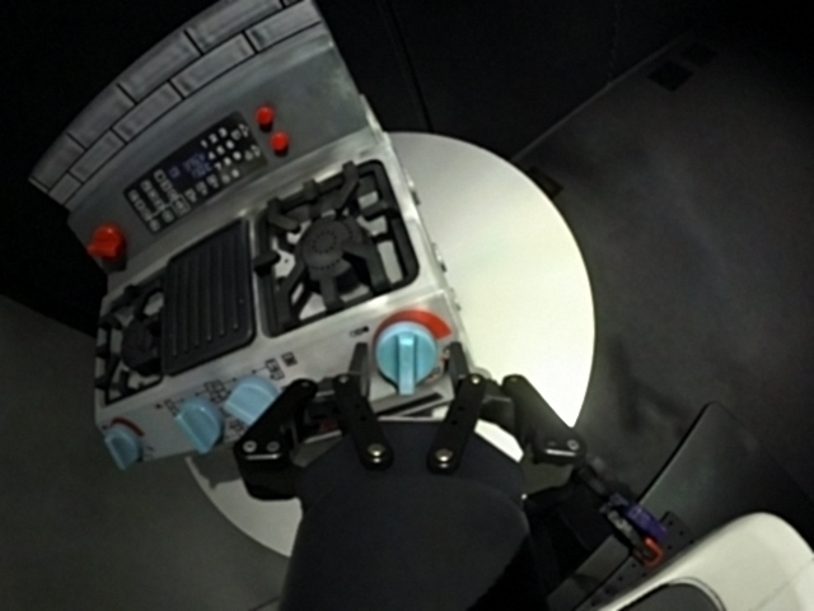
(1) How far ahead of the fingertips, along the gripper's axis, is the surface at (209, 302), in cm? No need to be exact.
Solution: 6 centimetres
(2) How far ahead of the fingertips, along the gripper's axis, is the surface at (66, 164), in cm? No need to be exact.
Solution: 9 centimetres
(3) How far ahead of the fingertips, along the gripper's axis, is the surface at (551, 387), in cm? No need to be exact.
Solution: 25 centimetres
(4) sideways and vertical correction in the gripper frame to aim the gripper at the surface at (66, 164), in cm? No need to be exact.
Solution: left 35 centimetres, then up 15 centimetres
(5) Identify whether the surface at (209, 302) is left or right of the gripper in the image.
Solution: left
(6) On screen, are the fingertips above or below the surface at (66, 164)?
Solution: below
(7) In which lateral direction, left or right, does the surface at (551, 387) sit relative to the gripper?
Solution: right
